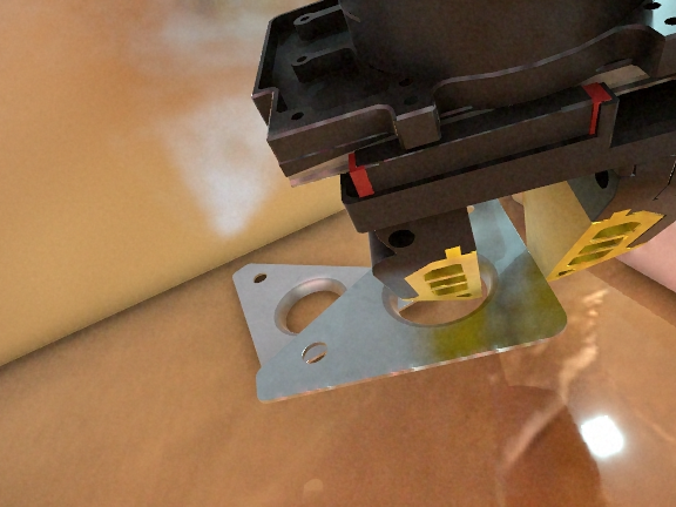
[request] Nearer to camera: the triangular bracket at 367,318, or pixel 86,28?
[reply] the triangular bracket at 367,318
[request] Nearer to camera: pixel 620,433, or pixel 238,457?
[reply] pixel 620,433
[request] Nearer to camera: pixel 122,342, or pixel 570,309?
[reply] pixel 570,309
[request] Nearer to camera: pixel 306,379, or pixel 83,132?
[reply] pixel 306,379
[request] need distance the triangular bracket at 367,318 to pixel 83,132
Report lengths in centimeters. Round it.
[reply] 17 cm
[request] Pixel 122,342 is how far from pixel 306,379 (centimeters)? Round it.
[reply] 19 cm
